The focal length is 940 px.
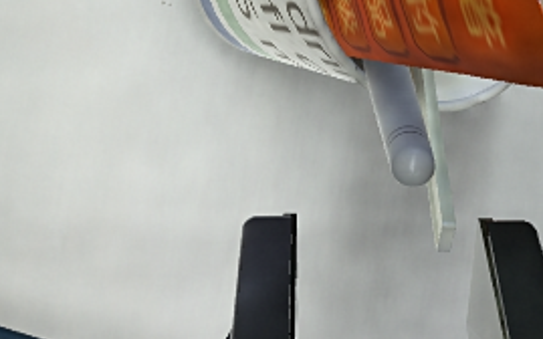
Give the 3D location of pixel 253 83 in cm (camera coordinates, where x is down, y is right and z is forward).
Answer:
(-3.3, -0.7, 36.0)

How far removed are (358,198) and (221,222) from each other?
0.200 ft

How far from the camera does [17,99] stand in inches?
12.72

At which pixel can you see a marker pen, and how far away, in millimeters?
(410, 170), 181 millimeters

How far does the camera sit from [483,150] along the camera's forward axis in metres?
0.411

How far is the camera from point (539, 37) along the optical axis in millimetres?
131

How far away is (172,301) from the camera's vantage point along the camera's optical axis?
356mm

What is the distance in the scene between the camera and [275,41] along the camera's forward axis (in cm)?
29.0

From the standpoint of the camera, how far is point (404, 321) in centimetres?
40.4

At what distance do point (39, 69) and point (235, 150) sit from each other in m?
0.078

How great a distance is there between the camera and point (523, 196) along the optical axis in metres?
0.424

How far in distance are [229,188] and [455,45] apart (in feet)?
0.674

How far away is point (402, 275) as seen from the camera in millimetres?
400

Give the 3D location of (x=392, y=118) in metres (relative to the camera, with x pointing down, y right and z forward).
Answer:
(-0.011, 0.026, 0.197)
